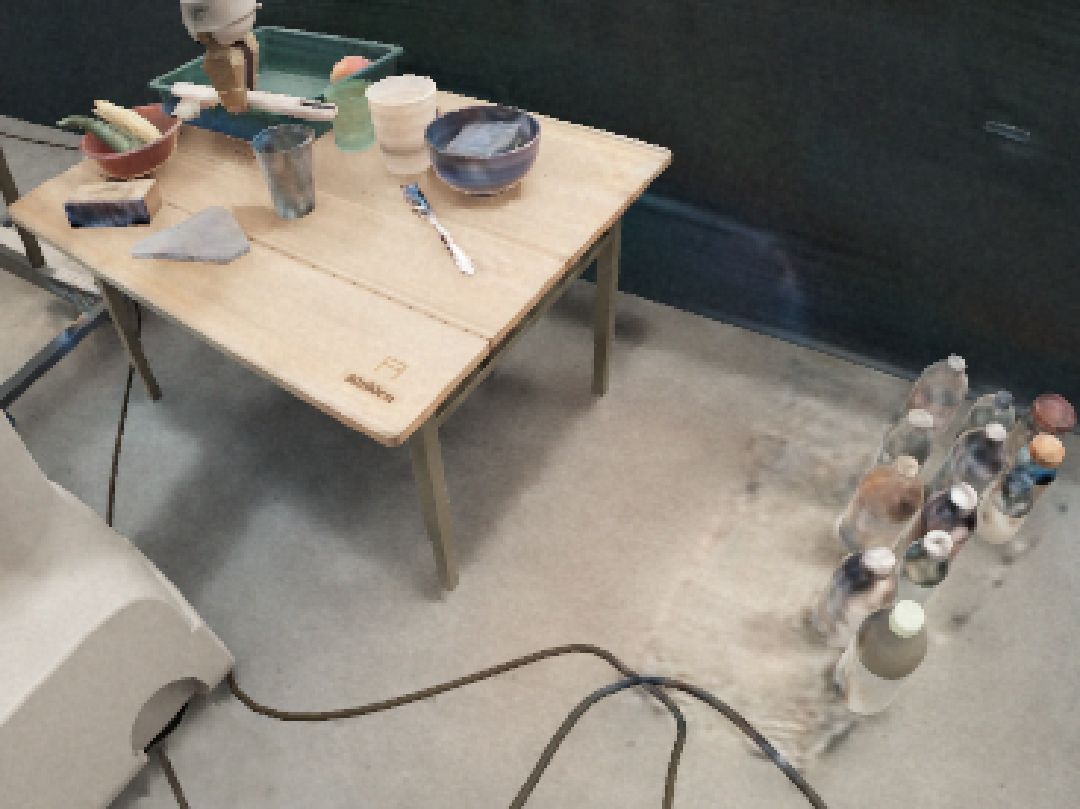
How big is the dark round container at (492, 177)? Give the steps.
Actual size ≈ 13.0 cm
Edges: (426, 151), (537, 151)
Size in the image = 537 - 426 = 111 px
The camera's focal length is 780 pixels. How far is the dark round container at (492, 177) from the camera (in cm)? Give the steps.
Distance = focal length × actual size / size in the image = 780 × 13.0 / 111 = 91.4 cm
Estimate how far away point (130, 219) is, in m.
0.919
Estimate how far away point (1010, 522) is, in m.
0.990
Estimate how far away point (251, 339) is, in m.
0.757
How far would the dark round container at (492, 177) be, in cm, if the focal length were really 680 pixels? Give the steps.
Distance = focal length × actual size / size in the image = 680 × 13.0 / 111 = 79.6 cm
